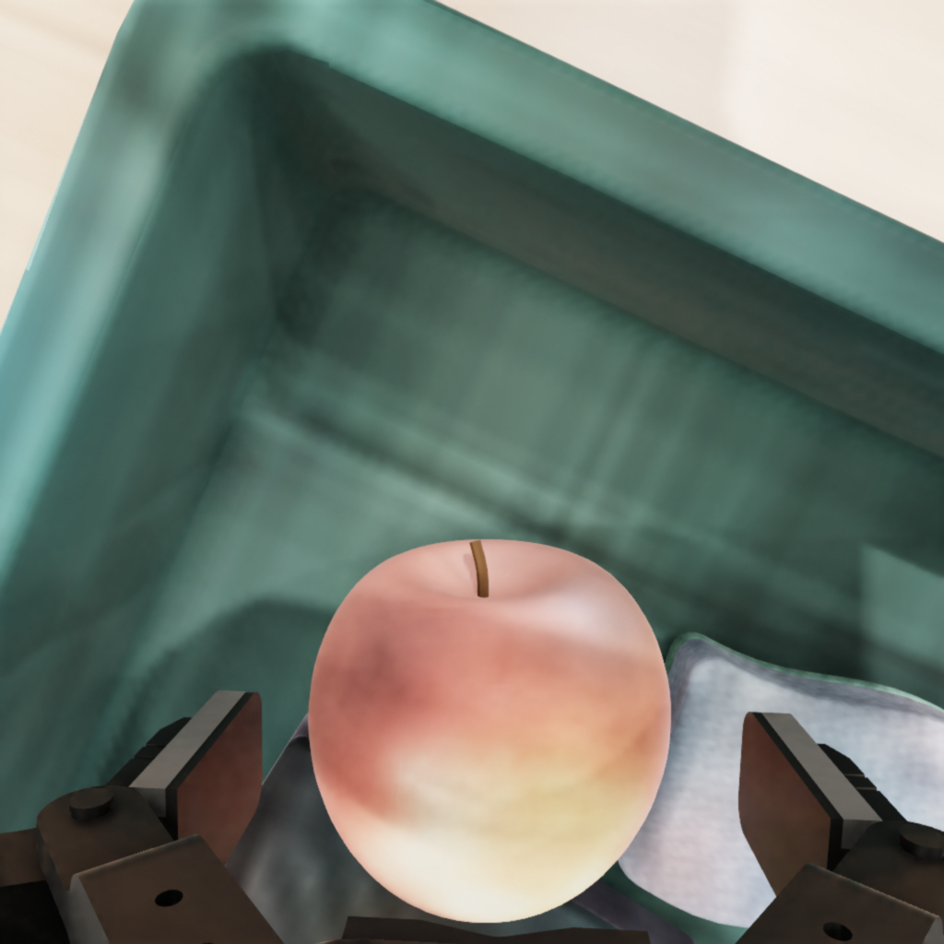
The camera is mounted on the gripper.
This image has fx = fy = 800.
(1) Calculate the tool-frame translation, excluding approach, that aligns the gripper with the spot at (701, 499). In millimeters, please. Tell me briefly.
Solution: You'd move 50 millimeters to the right and 36 millimeters up.
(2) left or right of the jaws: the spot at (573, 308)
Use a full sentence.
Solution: Compared with the jaws, the spot at (573, 308) is off to the right.
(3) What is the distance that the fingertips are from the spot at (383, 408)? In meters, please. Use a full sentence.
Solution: Right now, the spot at (383, 408) is 0.087 meters from the gripper tips.
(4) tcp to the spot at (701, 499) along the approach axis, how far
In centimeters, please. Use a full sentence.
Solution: To be level with the spot at (701, 499), the gripper must still advance 5.8 centimeters.
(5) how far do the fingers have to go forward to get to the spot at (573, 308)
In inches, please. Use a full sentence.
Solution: The axial distance from the jaws to the spot at (573, 308) is 2.3 inches.
